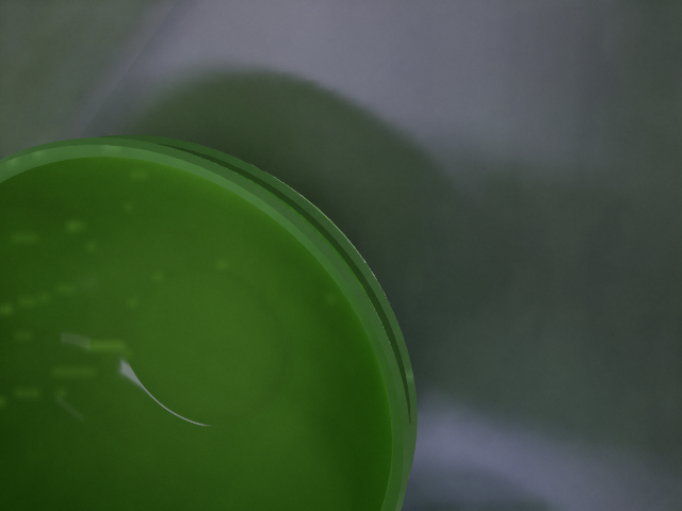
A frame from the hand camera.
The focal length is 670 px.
<question>What's the distance from my viewpoint to point (241, 509), in centimetres?</question>
<answer>17.8</answer>
<question>So how far is point (135, 324) from point (598, 320), in centimetres?</question>
<answer>12.5</answer>
<question>Checking: how far is point (16, 91) from my camera right now, in centimetres?</question>
<answer>16.0</answer>
<question>How far into the scene is point (598, 320), counting from the camera, in centimetres?</question>
<answer>17.9</answer>
<question>Please tell me the depth of point (273, 96) as seen from the camera. Give it in centimetres.</question>
<answer>18.2</answer>
